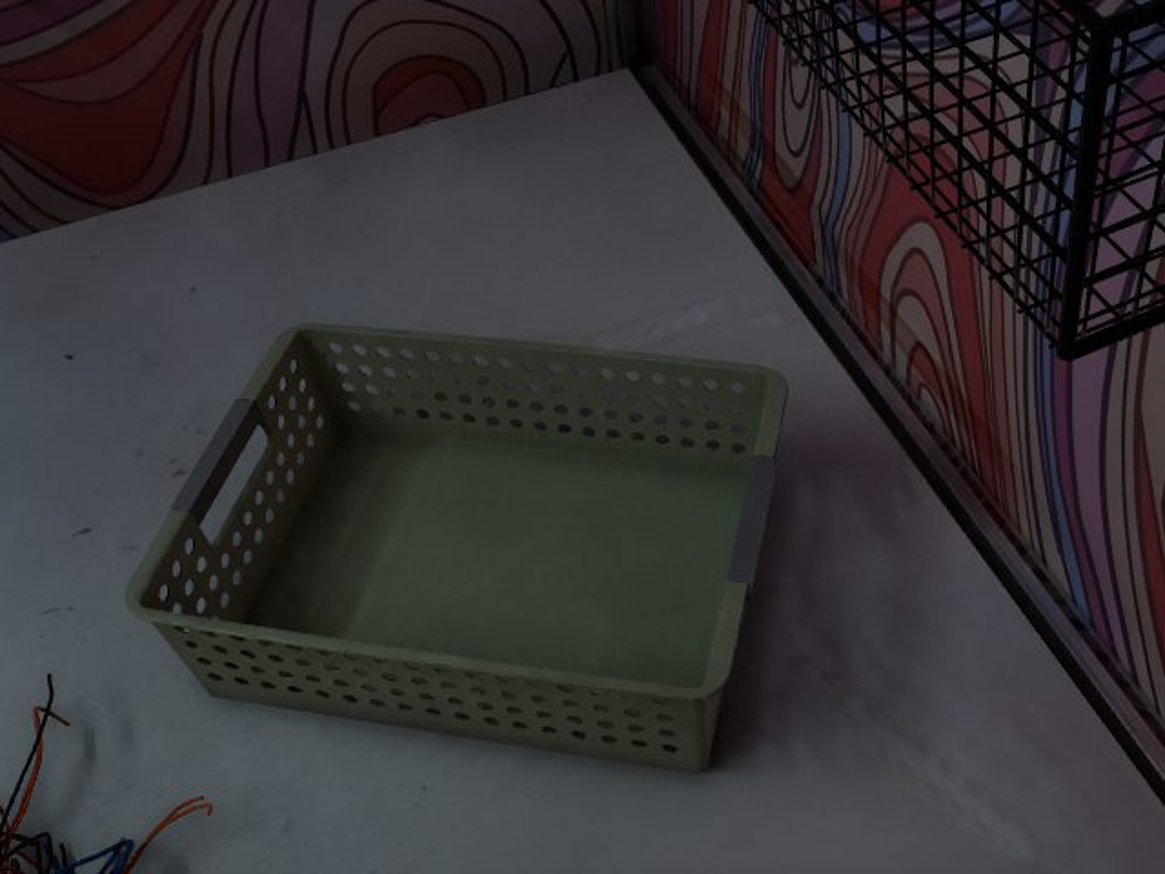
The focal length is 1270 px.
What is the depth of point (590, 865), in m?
0.587
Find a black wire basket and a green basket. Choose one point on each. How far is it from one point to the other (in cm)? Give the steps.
Black wire basket: pixel (1094, 62), depth ≈ 22.0 cm
Green basket: pixel (454, 521), depth ≈ 73.1 cm
Difference in the image plane ≈ 22.3 cm
Depth difference = 73.1 − 22.0 = 51.1 cm
Total distance = √(difference in the image plane² + depth difference²) = √(22.3² + 51.1²) = 55.8 cm
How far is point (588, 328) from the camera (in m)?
0.838
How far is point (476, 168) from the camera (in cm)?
97.2
